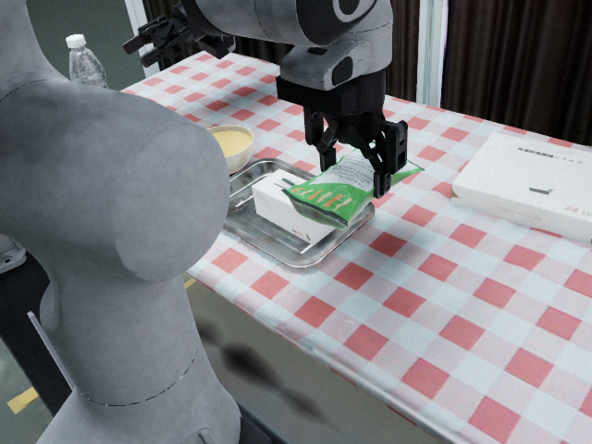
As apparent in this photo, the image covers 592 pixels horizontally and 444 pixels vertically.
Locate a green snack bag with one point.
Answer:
(339, 196)

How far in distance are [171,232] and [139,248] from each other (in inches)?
0.72

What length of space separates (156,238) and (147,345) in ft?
0.501

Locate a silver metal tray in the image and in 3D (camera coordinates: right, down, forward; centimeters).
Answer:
(276,241), at (-2.9, 2.9, 80.9)

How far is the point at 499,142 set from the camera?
2.906ft

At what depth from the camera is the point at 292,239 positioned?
31.84 inches

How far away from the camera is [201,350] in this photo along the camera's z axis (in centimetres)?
48.9

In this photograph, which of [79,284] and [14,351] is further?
[14,351]

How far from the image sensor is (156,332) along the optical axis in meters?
0.409

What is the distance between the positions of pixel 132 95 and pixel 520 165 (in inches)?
26.50

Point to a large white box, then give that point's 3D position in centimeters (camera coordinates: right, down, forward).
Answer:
[558, 174], at (38.2, -6.9, 80.4)

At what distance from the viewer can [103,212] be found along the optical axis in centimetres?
27.6

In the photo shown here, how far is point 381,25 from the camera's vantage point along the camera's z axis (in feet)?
1.837

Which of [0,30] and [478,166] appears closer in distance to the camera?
[0,30]

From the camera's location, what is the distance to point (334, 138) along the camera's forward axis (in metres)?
0.691

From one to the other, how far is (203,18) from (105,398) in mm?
353

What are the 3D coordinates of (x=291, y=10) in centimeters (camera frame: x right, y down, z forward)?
(-0.3, -17.7, 46.3)

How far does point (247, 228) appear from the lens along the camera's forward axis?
2.761 feet

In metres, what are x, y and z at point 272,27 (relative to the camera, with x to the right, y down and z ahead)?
(-0.021, -0.173, 0.490)
